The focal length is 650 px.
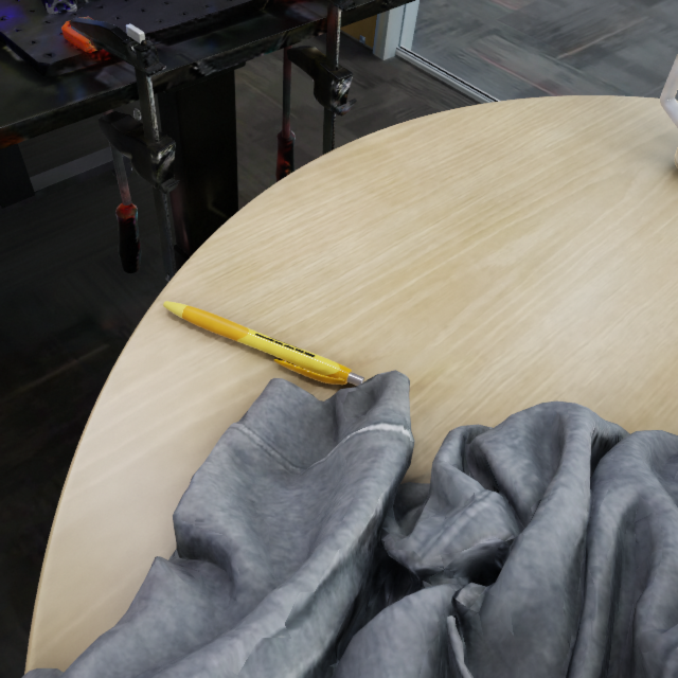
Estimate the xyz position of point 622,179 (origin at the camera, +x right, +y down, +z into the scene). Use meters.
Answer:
(0.243, -0.137, 0.561)

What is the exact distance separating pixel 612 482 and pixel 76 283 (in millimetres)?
1373

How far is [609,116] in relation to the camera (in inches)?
24.79

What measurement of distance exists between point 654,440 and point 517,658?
142 millimetres

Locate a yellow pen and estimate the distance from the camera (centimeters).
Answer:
(331, 373), 38.8 centimeters

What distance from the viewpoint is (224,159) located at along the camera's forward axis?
0.736 metres

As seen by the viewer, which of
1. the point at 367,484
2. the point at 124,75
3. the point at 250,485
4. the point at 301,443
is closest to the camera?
the point at 367,484

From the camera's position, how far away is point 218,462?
1.089 feet

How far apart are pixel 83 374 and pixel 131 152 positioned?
2.742 ft

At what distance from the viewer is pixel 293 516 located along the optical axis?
318 millimetres

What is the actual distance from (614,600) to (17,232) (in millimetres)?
1583

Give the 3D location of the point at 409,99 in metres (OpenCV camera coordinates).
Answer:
(0.222, -0.756, 2.060)

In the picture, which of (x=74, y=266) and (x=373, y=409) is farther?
(x=74, y=266)

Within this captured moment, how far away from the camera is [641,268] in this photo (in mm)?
486

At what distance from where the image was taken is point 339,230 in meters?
0.488

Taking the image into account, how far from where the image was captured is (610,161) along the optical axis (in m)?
0.578

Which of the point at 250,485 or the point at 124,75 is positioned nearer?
the point at 250,485

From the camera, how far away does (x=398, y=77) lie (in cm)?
214.1
